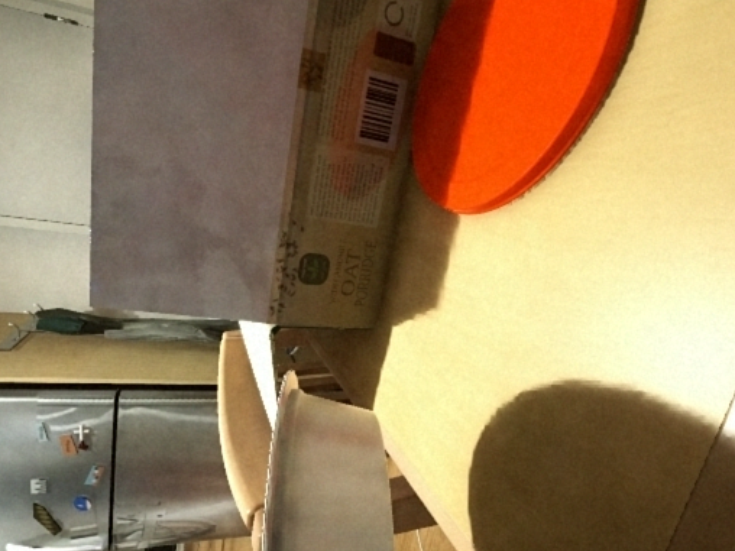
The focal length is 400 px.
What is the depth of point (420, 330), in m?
0.29
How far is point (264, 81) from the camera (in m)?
0.28
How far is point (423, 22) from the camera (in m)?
0.30
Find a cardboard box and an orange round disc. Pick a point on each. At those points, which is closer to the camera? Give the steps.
Cardboard box: pixel (232, 74), depth: about 27.5 cm
Orange round disc: pixel (502, 96), depth: about 21.9 cm
Compare the depths: 21.9 < 27.5
Closer to the camera: orange round disc
